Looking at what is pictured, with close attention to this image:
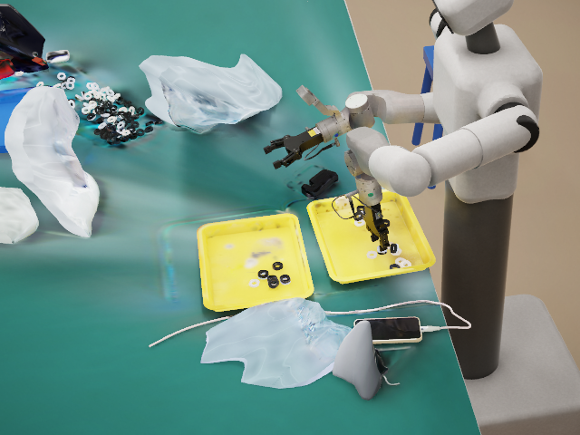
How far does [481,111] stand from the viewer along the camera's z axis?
2234 mm

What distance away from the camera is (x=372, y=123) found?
2693 millimetres

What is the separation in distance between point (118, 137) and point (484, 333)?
1.200 m

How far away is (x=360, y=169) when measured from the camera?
2.338 meters

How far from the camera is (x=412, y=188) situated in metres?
2.021

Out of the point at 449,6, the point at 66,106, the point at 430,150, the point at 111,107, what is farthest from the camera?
the point at 111,107

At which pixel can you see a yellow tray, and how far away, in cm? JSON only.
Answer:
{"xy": [233, 248], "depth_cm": 259.9}

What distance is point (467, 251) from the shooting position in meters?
2.586

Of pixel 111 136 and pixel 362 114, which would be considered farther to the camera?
pixel 111 136

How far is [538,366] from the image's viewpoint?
9.433 ft

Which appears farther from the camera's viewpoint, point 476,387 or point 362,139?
point 476,387

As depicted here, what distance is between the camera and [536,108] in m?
2.296

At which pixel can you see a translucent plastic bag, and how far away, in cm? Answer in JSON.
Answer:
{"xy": [314, 341], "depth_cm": 229.7}

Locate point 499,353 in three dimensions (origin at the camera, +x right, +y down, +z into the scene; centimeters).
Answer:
(58.6, 38.1, 287.6)

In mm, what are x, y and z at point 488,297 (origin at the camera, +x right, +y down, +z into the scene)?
(517, 209, 2675)

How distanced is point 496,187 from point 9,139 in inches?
50.99

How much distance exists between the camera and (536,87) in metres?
2.261

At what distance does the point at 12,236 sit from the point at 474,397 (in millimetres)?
1303

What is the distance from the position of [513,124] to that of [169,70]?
128.9cm
